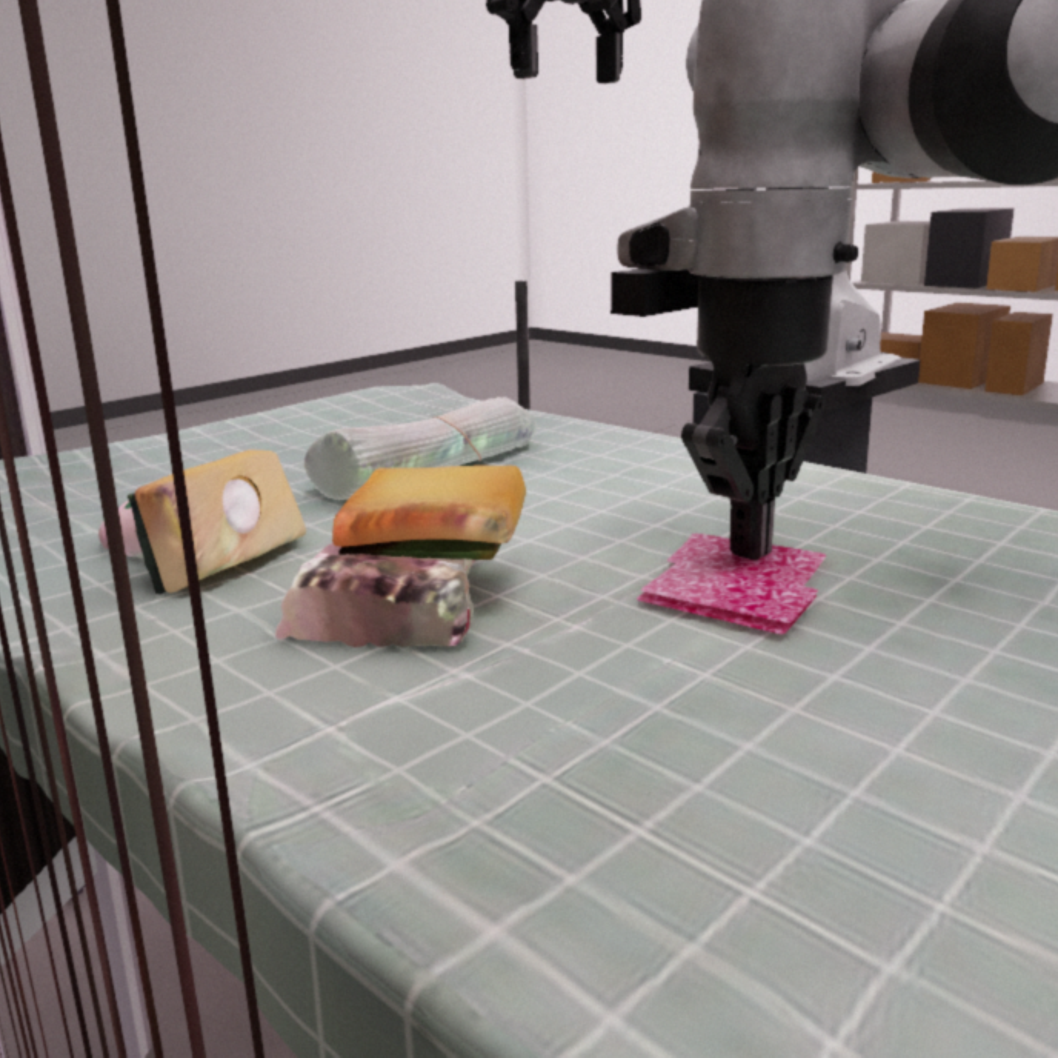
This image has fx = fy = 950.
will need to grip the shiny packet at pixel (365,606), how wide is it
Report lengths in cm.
Approximately 4.6 centimetres
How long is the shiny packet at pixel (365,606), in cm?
Approximately 9.7 centimetres
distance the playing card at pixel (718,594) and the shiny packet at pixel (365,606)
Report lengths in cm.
Approximately 19.6 centimetres
